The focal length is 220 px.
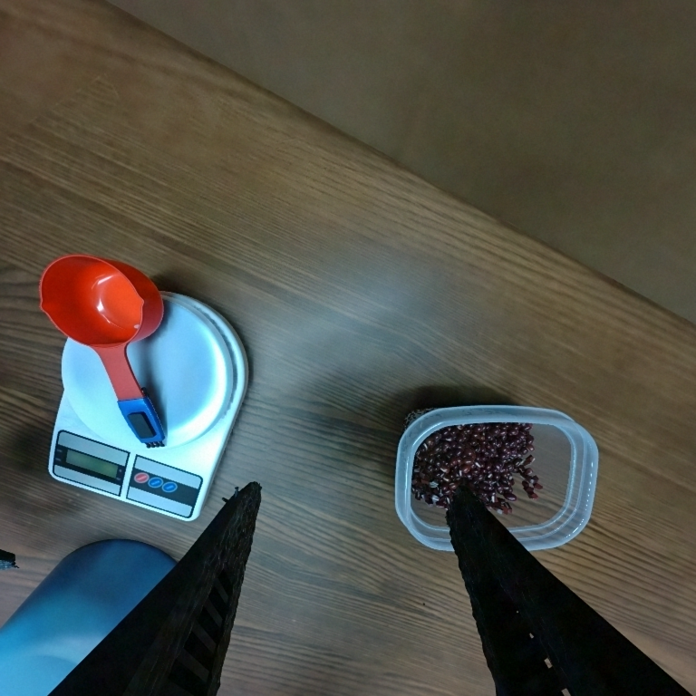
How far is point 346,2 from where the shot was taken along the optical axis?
0.13 m

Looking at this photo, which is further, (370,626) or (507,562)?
(370,626)

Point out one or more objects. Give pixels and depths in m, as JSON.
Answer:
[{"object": "clear plastic container", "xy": [571, 512], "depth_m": 0.186}, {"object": "red scoop", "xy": [86, 300], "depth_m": 0.171}]

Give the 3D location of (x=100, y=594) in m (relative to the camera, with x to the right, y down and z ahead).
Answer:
(-0.231, 0.231, 0.202)

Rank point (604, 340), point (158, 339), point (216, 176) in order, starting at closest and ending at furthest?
point (158, 339) → point (216, 176) → point (604, 340)

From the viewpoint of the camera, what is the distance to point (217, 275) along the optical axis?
0.22 metres

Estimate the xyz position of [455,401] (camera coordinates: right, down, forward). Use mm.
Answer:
(121, 61, 244)

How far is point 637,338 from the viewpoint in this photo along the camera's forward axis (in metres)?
0.25

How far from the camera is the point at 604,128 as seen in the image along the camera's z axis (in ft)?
0.43

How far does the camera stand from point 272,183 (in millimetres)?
215

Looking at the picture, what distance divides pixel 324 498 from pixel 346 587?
0.387 feet

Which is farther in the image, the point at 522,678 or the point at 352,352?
the point at 352,352

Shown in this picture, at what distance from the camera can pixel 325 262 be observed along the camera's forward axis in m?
0.22

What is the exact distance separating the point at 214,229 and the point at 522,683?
0.33 metres

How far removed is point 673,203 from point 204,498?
46.3cm

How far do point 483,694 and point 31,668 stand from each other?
19.21 inches

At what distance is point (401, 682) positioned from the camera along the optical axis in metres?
0.28

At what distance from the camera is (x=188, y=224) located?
0.21m
